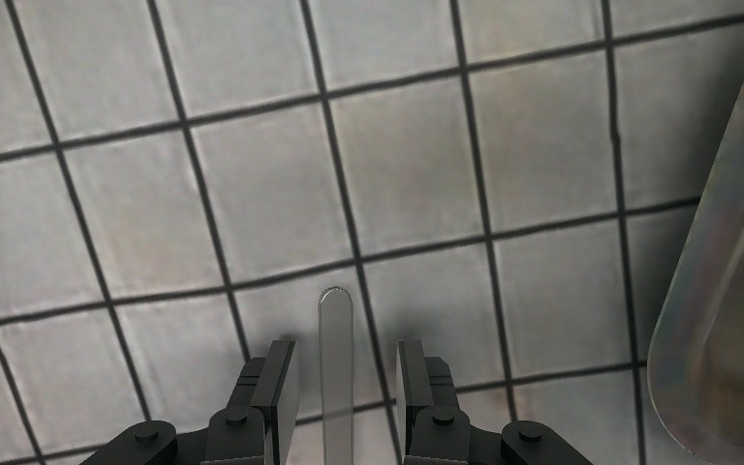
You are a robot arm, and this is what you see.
Is the spot at [722, 314] left or right of the gripper, and by how much? Report lengths in inches. Answer in a sentence.
It's 4 inches right.
You're trying to reach the spot at [716, 314]. Move left or right? Tell me briefly.
Easy: right.
What's the fingertip-to-target distance if the target is the spot at [740, 251]? Report lengths in inches. Answer in a sentence.
The gap is 5 inches.
